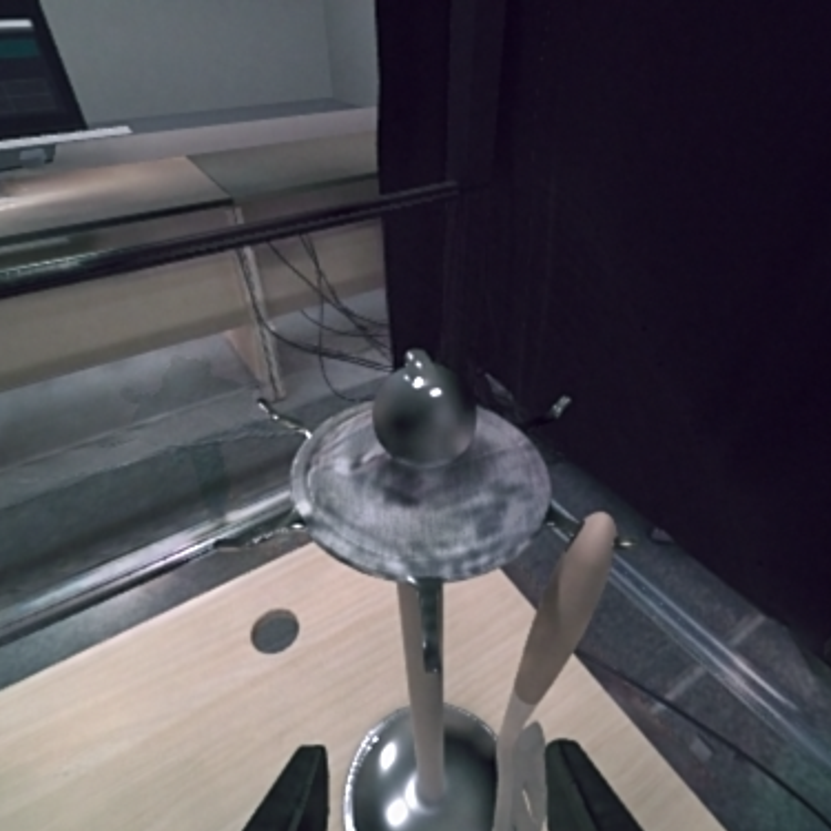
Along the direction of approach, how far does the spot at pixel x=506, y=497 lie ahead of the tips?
Something like 7.6 centimetres.
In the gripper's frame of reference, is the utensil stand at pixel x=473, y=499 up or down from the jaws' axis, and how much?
A correction of 1.5 centimetres up.
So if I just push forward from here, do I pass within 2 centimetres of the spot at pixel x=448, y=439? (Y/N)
N
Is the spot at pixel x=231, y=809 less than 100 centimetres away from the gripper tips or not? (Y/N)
Y
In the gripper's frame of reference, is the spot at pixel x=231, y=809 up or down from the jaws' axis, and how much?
Move the gripper 35.3 centimetres down.
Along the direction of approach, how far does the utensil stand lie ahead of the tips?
Roughly 7.2 centimetres ahead of the tips.
